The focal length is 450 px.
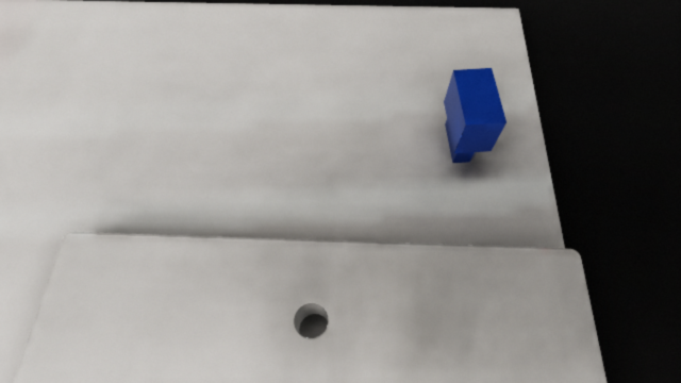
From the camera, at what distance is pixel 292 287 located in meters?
0.12

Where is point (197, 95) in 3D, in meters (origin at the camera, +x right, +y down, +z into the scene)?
(-0.055, -0.037, 0.171)

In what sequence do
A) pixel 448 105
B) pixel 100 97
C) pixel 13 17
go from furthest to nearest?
pixel 13 17 → pixel 100 97 → pixel 448 105

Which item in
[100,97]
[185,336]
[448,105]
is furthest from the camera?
[100,97]

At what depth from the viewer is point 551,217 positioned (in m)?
0.15

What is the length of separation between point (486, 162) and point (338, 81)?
0.06 m

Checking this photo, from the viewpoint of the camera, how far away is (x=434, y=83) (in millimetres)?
172

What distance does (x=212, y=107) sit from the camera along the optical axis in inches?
6.62

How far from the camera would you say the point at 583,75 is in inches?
7.11

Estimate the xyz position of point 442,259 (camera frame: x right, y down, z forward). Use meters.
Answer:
(0.029, 0.019, 0.126)

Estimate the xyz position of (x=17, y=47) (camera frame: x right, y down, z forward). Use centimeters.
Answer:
(-13.2, -5.9, 18.3)

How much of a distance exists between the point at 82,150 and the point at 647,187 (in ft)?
0.66

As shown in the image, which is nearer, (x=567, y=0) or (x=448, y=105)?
(x=448, y=105)

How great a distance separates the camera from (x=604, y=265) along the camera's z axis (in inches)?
5.72

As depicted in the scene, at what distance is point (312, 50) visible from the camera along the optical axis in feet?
0.59

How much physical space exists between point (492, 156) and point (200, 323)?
10.9 cm

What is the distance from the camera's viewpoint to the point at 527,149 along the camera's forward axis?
158mm

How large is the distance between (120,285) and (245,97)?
8.1 cm

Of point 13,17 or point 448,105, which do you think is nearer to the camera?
point 448,105

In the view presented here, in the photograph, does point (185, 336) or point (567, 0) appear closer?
point (185, 336)

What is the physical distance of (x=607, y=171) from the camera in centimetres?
16.1

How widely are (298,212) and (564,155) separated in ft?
0.33

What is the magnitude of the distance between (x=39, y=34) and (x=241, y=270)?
0.14 m
